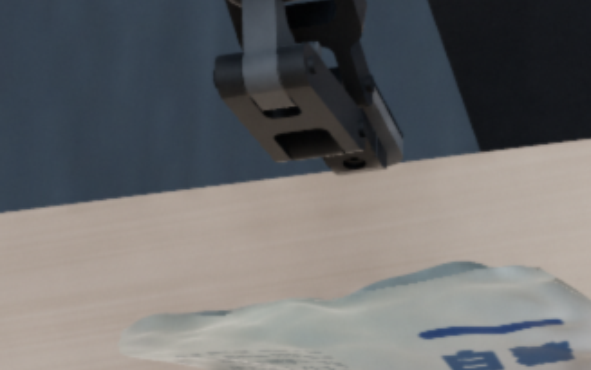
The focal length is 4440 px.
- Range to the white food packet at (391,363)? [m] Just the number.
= 1.36
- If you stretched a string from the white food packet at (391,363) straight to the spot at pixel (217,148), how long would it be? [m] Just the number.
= 1.26
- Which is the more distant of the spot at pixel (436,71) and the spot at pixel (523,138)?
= spot at pixel (436,71)
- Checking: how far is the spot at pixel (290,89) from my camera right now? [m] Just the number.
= 1.14
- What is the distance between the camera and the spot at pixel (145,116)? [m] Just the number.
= 2.65
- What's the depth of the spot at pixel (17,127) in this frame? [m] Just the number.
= 2.67
